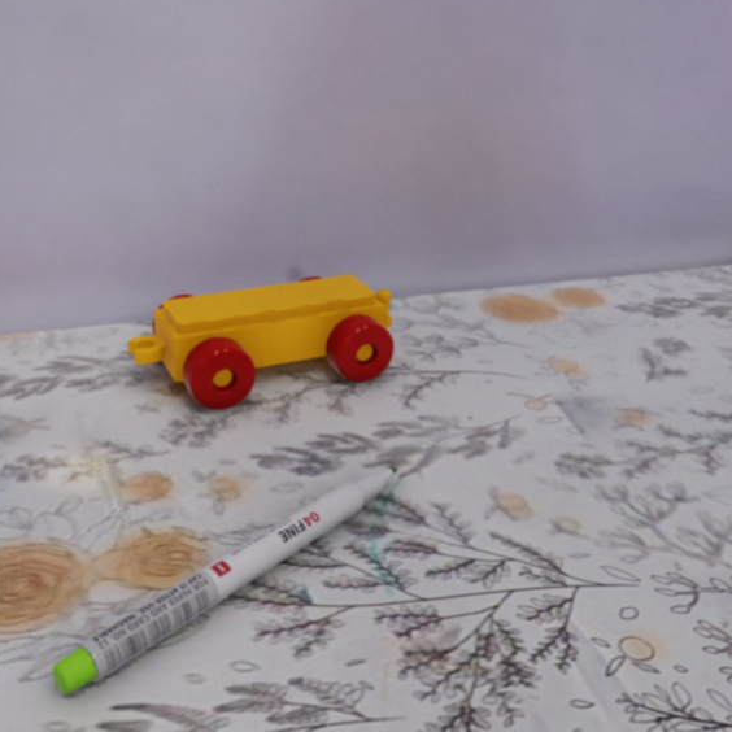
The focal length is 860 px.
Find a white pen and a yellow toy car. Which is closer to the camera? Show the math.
White pen: pixel (69, 676), depth ≈ 21.3 cm
Yellow toy car: pixel (222, 345), depth ≈ 34.1 cm
Depths: 21.3 < 34.1
Answer: white pen
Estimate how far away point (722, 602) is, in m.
0.26
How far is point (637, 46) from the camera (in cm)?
49.3
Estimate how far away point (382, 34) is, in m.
0.45
